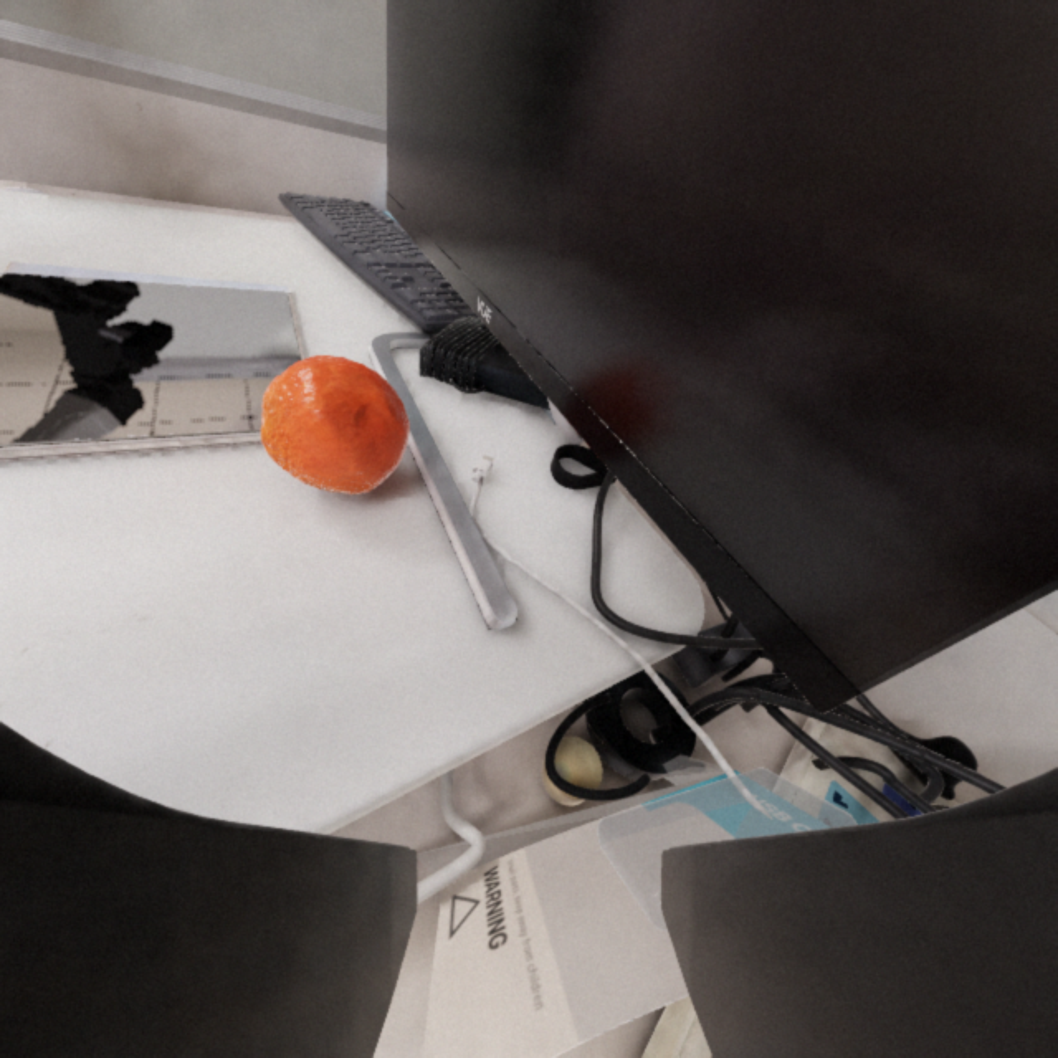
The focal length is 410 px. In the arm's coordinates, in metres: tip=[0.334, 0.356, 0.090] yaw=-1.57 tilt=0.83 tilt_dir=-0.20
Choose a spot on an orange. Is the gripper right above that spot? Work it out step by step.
Orange: pixel (311, 400)
Going straight down, the gripper lands at: (471, 897)
Gap right in the picture ~ -0.103 m
Gap up in the picture ~ 0.174 m
Picture right, in the arm's axes = (cos(yaw), sin(yaw)) = (cos(-1.57), sin(-1.57)) = (0.001, -1.000)
Picture up, in the arm's axes = (-sin(yaw), cos(yaw)) = (1.000, 0.001)
Move = gap right * picture right + gap up * picture up = -0.103 * (0.001, -1.000) + 0.174 * (1.000, 0.001) = (0.174, 0.103) m
New position = tip + move = (0.334, 0.356) + (0.174, 0.103) = (0.508, 0.459) m
Distance to move = sqrt(0.174**2 + 0.103**2) = 0.202 m
Lined up (within 0.02 m)? 0.202 >= 0.02, so no
